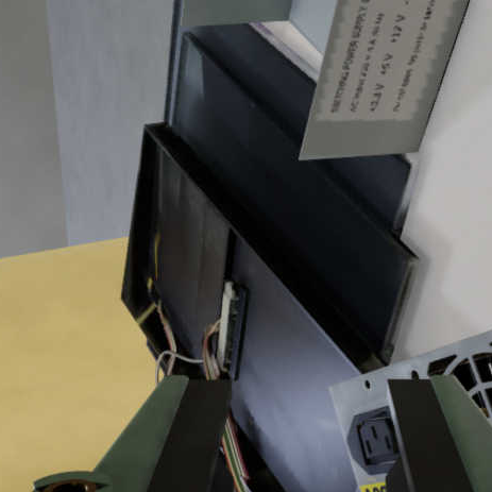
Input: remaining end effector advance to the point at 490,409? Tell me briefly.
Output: 5 in.
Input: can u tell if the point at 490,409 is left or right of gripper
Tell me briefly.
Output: I'm going with right.
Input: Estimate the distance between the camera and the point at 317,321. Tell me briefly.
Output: The camera is 23 in from the point at 317,321.
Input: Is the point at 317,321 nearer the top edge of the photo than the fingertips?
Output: Yes.
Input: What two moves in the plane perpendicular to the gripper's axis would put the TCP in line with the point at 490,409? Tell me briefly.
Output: Move the gripper 2 in right and 2 in down.
